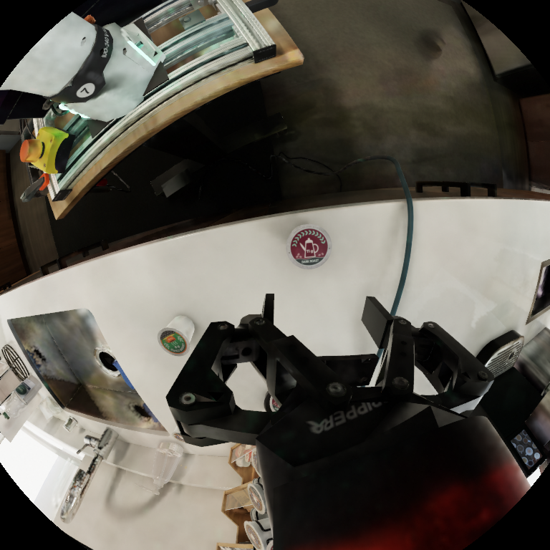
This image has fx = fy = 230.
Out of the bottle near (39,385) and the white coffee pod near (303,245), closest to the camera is the white coffee pod.
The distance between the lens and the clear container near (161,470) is 38.9 cm.
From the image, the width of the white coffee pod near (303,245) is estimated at 5.1 cm.
